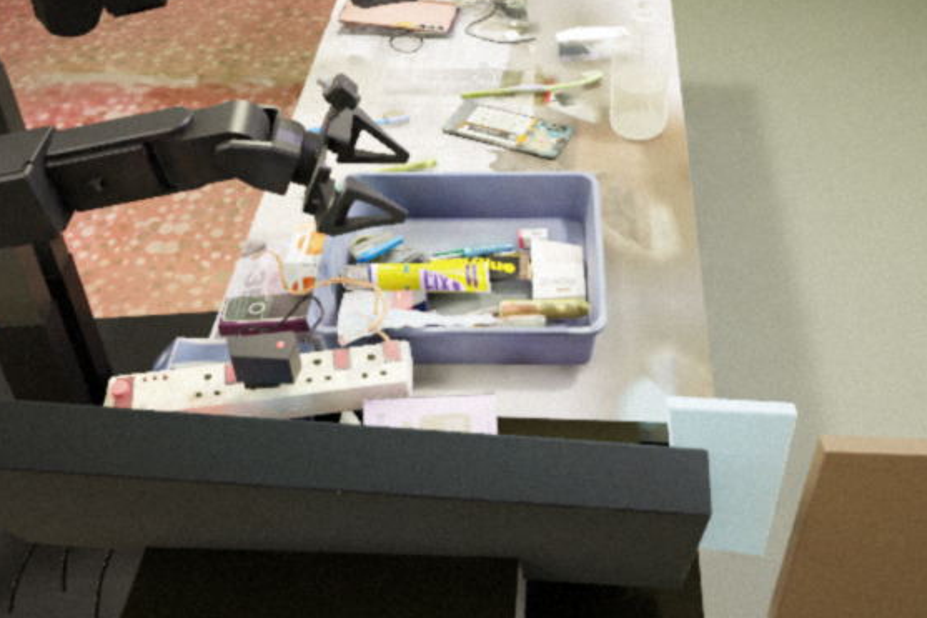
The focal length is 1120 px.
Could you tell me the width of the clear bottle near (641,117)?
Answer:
The clear bottle near (641,117): about 0.07 meters.
